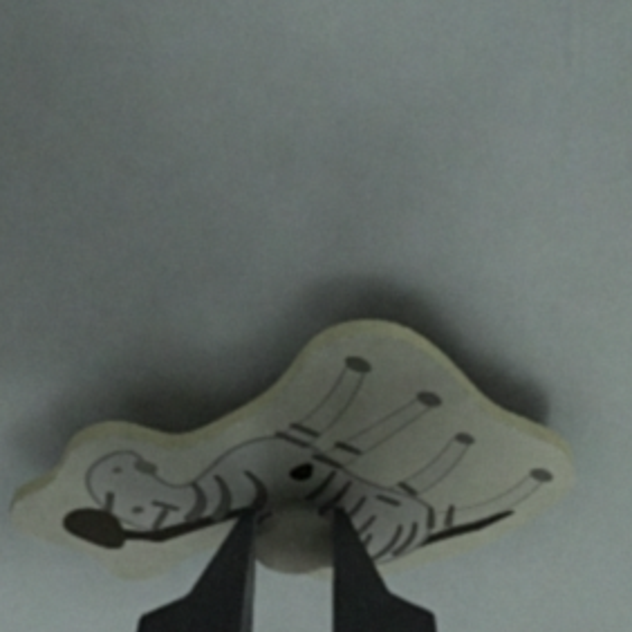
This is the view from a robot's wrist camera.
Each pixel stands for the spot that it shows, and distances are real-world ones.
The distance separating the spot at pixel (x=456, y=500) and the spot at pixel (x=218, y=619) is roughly 4.9 centimetres.
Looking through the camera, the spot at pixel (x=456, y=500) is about 17.9 centimetres away.
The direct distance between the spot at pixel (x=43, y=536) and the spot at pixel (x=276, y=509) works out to 3.8 centimetres.
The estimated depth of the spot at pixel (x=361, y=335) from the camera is 15.4 centimetres.
